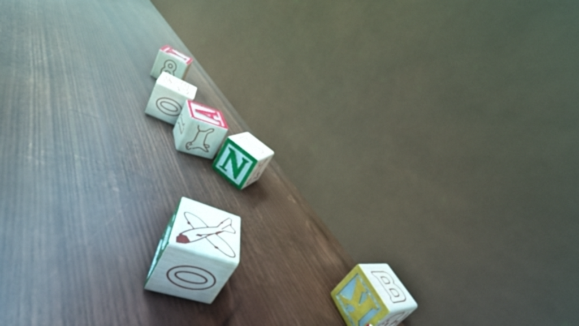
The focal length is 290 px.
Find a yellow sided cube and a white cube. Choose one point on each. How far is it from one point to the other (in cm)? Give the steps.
Yellow sided cube: at (381, 303), depth ≈ 15.2 cm
White cube: at (197, 126), depth ≈ 21.0 cm
Gap across the image ≈ 15.3 cm
Depth gap = 21.0 − 15.2 = 5.8 cm
Total distance = √(gap across the image² + depth gap²) = √(15.3² + 5.8²) = 16.4 cm
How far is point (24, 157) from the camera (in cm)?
14.1
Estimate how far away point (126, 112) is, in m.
0.222
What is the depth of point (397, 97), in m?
0.214
